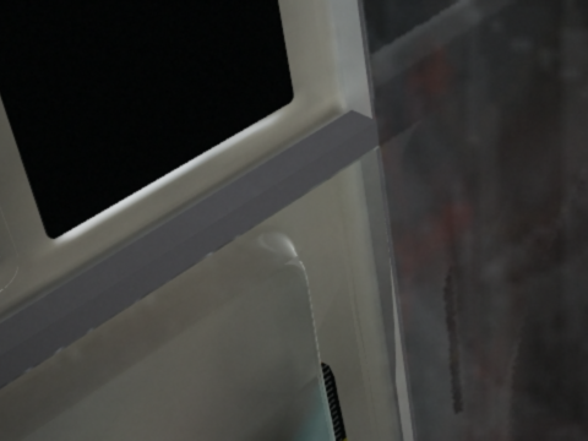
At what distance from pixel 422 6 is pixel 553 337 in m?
0.14

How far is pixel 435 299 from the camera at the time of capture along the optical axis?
51.6 cm

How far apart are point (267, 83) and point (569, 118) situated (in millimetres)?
126

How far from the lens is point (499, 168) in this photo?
17.27 inches

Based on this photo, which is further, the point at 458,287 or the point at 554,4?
the point at 458,287

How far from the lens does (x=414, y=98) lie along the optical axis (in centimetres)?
45.6

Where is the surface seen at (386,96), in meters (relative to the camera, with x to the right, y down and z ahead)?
(0.037, -0.049, 0.469)

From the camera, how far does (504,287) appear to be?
47.3cm

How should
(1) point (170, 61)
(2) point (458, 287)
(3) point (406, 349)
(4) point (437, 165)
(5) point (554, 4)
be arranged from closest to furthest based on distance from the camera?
(5) point (554, 4) → (1) point (170, 61) → (4) point (437, 165) → (2) point (458, 287) → (3) point (406, 349)

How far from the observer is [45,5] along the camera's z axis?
389mm

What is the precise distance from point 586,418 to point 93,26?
0.25 meters

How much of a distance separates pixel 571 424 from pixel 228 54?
0.673 feet

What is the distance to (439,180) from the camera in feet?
1.54

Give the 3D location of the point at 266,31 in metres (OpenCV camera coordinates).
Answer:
(-0.011, -0.073, 0.458)

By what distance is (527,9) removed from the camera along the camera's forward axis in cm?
38.7

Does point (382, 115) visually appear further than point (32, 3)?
Yes

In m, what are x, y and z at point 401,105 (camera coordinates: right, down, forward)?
(0.042, -0.045, 0.465)

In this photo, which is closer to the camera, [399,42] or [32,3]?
[32,3]

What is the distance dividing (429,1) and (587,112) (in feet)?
0.23

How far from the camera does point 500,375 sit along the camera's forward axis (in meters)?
0.51

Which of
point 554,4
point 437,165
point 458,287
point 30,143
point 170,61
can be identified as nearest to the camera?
point 554,4

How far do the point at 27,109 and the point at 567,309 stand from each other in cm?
21.2

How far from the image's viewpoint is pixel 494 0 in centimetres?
39.7
